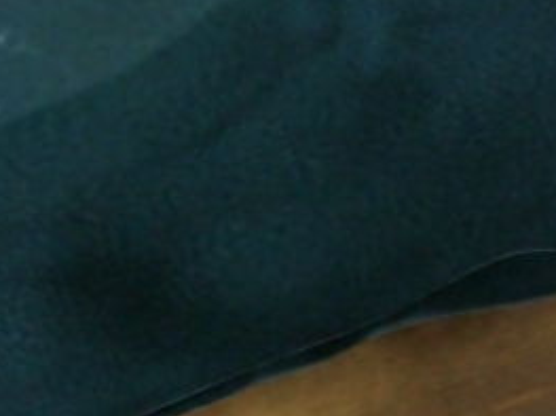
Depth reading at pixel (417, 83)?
About 176 millimeters.
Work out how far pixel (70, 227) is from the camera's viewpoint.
About 183 millimeters.
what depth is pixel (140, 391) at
About 199 millimeters.
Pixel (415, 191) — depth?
About 189 millimeters.
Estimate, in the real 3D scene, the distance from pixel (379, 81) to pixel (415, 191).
About 22 millimeters.
